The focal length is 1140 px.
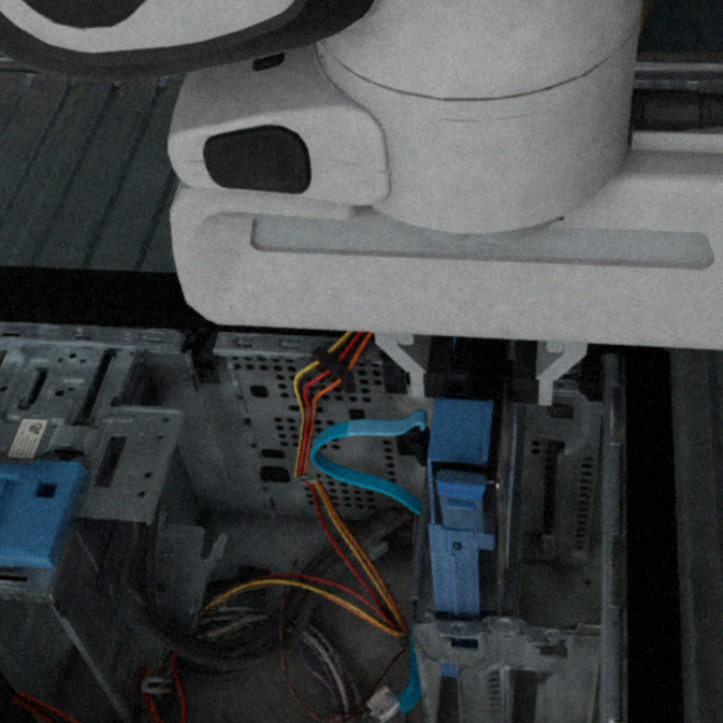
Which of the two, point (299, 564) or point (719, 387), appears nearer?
point (299, 564)

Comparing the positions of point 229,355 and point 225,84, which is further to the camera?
point 229,355

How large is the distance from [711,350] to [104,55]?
1.863 feet

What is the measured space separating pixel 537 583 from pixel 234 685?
0.170 metres

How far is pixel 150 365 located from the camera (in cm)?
57.4

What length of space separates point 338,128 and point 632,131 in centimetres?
9.0

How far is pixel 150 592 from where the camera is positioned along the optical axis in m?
0.549

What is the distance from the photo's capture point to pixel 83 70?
258 mm

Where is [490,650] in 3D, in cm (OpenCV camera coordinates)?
(5.2, 11.7, 46.8)

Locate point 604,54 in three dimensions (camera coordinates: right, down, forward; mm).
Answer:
(60, -76, 280)

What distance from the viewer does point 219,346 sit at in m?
0.541

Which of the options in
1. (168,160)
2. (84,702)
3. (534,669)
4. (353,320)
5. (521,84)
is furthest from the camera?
(168,160)

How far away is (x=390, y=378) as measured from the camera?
20.85 inches

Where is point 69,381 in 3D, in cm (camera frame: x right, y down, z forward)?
(-13.8, 0.9, 54.5)

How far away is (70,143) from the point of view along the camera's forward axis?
925 mm

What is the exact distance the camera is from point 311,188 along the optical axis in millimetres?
321

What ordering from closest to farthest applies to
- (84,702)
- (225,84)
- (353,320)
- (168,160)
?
(225,84)
(353,320)
(84,702)
(168,160)

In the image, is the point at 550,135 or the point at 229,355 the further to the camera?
the point at 229,355

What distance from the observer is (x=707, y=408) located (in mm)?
695

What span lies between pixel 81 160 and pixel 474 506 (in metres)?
0.645

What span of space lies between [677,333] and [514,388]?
0.070m

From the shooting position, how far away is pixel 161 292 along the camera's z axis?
0.567 metres

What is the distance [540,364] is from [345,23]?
0.184 meters
